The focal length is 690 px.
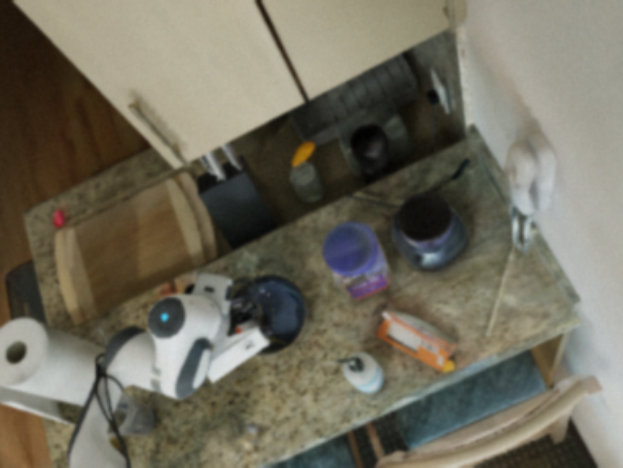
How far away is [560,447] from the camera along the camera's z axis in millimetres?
2225

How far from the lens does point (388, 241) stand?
159.3 cm

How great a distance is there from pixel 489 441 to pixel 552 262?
373 mm

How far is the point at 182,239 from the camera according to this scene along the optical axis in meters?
1.83

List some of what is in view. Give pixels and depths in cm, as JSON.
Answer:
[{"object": "trail mix jar", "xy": [377, 275], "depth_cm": 145.3}, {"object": "wooden cutting board", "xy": [60, 236], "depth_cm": 195.3}, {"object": "white paper towel roll", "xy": [34, 368], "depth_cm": 138.5}]

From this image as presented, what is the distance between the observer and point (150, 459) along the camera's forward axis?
1.55 meters

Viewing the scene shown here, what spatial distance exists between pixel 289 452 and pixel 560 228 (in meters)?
0.73

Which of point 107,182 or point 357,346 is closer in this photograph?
point 357,346

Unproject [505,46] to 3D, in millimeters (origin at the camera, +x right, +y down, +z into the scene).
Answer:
(300, -290, 1063)

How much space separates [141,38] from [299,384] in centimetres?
84.5

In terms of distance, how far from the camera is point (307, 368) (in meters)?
1.53

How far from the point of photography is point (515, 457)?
2.25 metres

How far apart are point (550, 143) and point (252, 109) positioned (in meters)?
0.49

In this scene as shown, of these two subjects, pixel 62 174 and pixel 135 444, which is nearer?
pixel 135 444

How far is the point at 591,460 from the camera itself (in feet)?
6.99

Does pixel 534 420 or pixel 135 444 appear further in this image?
pixel 135 444

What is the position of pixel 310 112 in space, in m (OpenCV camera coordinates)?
(-0.002, -0.332, 1.903)

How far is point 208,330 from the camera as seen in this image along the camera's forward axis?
1.23 metres
